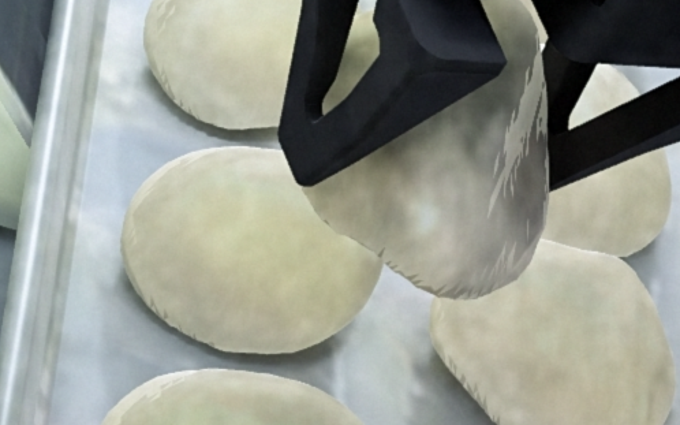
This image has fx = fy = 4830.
The distance from the camera to the tray dough ball seen at (555, 358) is 1.24 meters.
A straight line from point (22, 412) to the tray dough ball seen at (555, 358) would be 0.15 meters long.
In this image, the depth of point (22, 412) is roughly 1.16 meters.
The photo places point (185, 8) at a depth of 1.29 meters.
The range from the camera to point (167, 346) is 1.24 meters.
